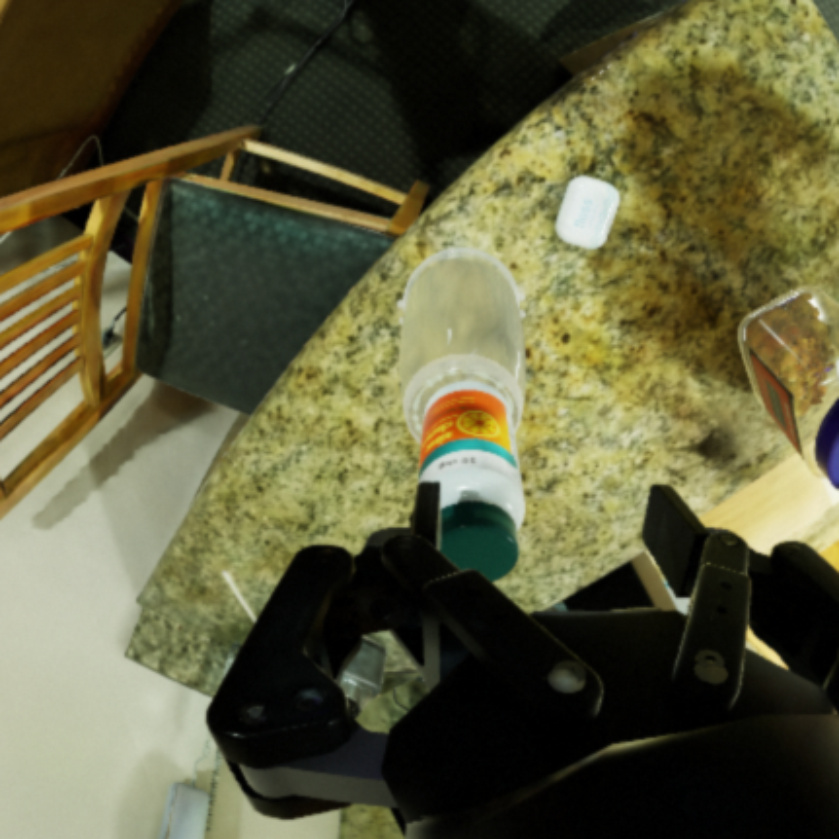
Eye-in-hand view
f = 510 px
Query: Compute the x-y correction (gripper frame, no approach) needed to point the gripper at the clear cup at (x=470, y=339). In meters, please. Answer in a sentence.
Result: To center the clear cup at (x=470, y=339) on the tool axis, the gripper moves 0.02 meters to the left and 0.04 meters up.
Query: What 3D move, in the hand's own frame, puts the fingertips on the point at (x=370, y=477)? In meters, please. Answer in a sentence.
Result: Measured from the fingertips in the tool frame, the point at (x=370, y=477) lies 0.13 meters to the left, 0.14 meters down and 0.37 meters forward.
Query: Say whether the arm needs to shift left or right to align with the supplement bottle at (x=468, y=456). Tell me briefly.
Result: Confirmed: left.
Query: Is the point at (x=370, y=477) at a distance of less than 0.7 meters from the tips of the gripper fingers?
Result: yep
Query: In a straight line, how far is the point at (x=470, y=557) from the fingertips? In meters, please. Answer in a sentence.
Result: I'd put it at 0.05 meters.
